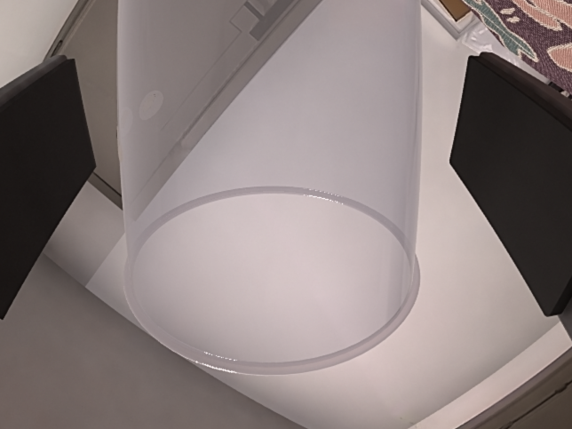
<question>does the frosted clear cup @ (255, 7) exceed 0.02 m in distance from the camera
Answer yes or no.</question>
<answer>yes</answer>
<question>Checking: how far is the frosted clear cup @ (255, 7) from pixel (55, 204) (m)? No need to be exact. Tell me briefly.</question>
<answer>Somewhere around 0.06 m.</answer>
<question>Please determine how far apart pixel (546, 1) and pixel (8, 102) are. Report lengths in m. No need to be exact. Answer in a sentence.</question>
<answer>I get 0.39 m.</answer>
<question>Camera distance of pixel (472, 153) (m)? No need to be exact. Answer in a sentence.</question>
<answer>It's roughly 0.09 m from the lens.</answer>
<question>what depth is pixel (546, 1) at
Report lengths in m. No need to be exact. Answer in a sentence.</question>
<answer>The depth is 0.28 m.</answer>
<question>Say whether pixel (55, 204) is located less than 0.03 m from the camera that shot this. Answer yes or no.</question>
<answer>no</answer>
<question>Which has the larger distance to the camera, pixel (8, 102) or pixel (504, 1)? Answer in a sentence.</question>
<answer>Pixel (504, 1) is further.</answer>
